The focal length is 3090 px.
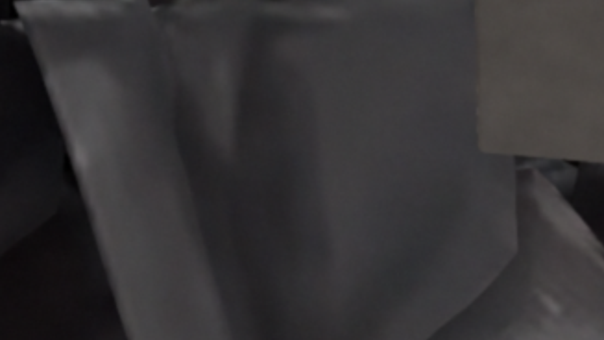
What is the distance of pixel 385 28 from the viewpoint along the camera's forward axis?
0.383 meters

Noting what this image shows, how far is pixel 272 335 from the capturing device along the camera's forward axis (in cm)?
37.1

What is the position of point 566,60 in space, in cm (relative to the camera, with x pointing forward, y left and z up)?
(30.3, -2.6, 1.1)

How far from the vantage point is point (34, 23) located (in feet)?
1.227

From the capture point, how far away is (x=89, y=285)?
0.433 meters

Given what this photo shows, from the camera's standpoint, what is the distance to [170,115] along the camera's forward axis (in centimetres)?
37.4

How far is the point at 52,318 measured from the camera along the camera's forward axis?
16.88 inches

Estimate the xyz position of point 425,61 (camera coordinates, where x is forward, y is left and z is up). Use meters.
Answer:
(0.384, -0.015, 0.013)

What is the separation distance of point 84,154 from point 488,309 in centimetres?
5.7

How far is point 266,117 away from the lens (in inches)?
14.90

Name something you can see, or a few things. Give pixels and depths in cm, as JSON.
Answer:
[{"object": "dark grey creased sheet", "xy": [300, 183], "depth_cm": 37.8}]

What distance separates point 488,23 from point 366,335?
0.082 meters

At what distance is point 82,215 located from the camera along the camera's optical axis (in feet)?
1.434
